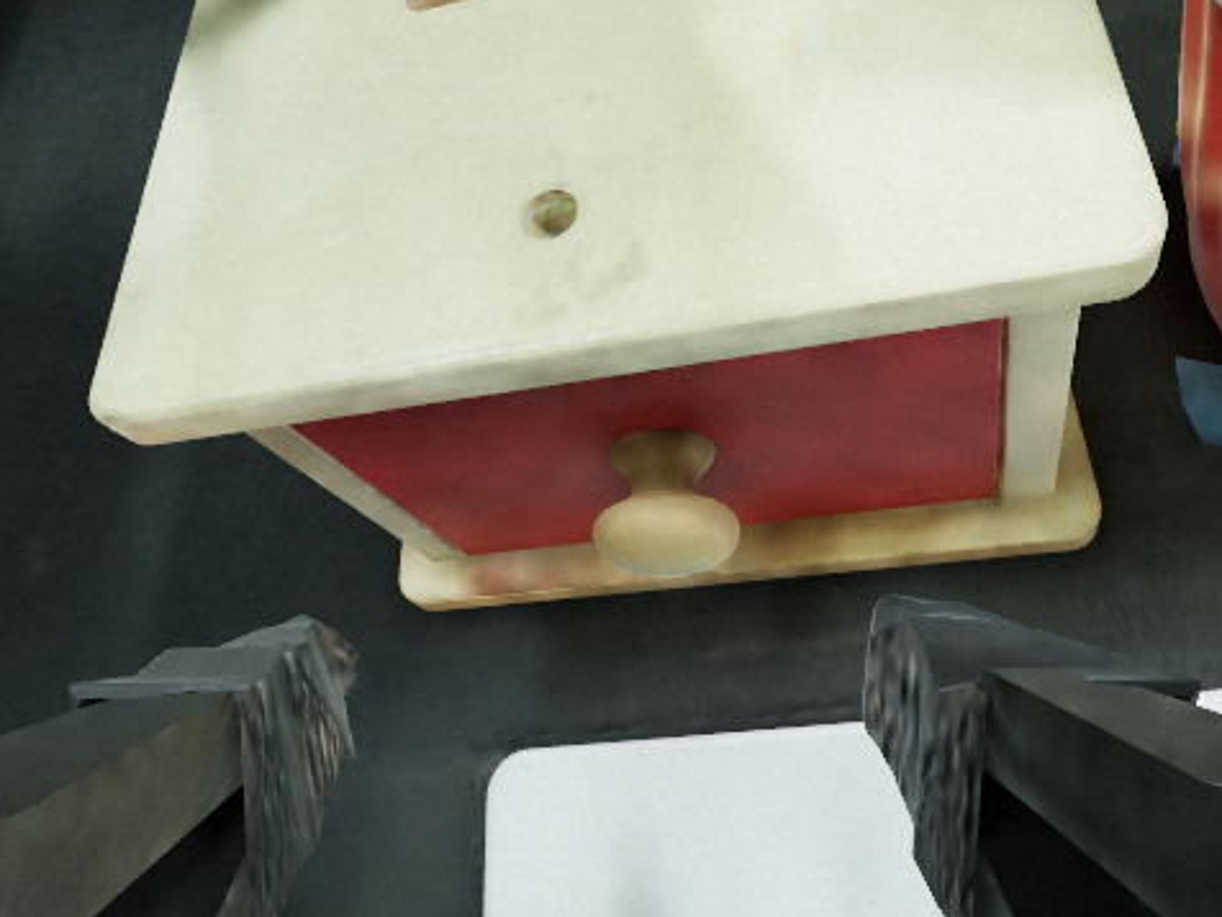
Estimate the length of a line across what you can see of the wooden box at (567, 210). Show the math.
True size ≈ 15.0 cm
Edges: (100, 358), (1109, 39)
Apparent size = √((1109 - 100)² + (358 - 39)²) = 1058 px
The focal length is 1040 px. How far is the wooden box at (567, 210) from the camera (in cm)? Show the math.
Depth = focal length × true size / apparent size = 1040 × 15.0 / 1058 = 14.7 cm
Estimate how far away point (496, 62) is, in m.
0.166
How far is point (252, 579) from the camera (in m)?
0.261
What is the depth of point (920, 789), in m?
0.093
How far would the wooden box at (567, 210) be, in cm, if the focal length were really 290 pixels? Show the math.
Depth = focal length × true size / apparent size = 290 × 15.0 / 1058 = 4.1 cm
